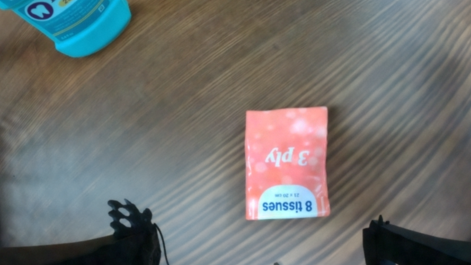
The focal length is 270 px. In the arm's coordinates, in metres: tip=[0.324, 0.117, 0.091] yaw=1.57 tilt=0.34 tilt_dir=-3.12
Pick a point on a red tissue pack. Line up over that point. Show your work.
Red tissue pack: at (292, 188)
Spot straight below the gripper: (261, 209)
Offset right in the image: about 0.020 m
Offset up in the image: about 0.014 m
Image right, in the arm's axes = (cos(yaw), sin(yaw)) = (cos(1.57), sin(1.57)) = (0.001, 1.000)
Image up, in the arm's axes = (-sin(yaw), cos(yaw)) = (-1.000, 0.001)
Move = offset right * image right + offset up * image up = 0.020 * (0.001, 1.000) + 0.014 * (-1.000, 0.001) = (-0.014, 0.020) m
New position = tip + move = (0.324, 0.117) + (-0.014, 0.020) = (0.310, 0.137) m
Distance to move = sqrt((-0.014)^2 + 0.020^2) = 0.024 m
Lined up already (within 0.02 m)? 0.024 >= 0.02, so no
